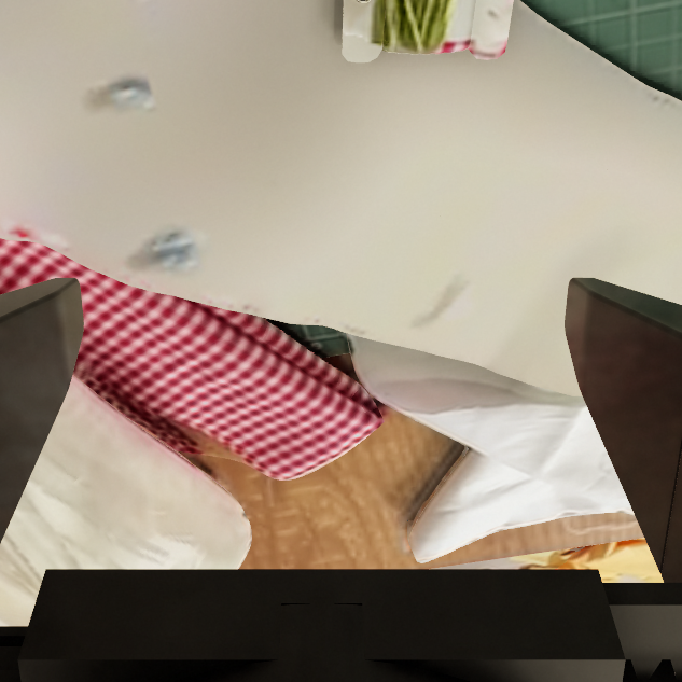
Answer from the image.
Input: Find the distance between the point at 571,106 and the camera. Answer in mm.
Output: 286 millimeters
Input: Compute the norm of the vector from the point at 398,221 to the point at 449,623. Answer in mm.
Output: 222 millimeters
Input: How far back from the lens is the point at 547,434 (mm)?
Output: 389 millimeters
Input: camera to the point at 398,221 distance pls
Answer in mm.
Output: 312 millimeters
Input: What distance is the point at 449,623 from the camera at (mm)?
Output: 97 millimeters
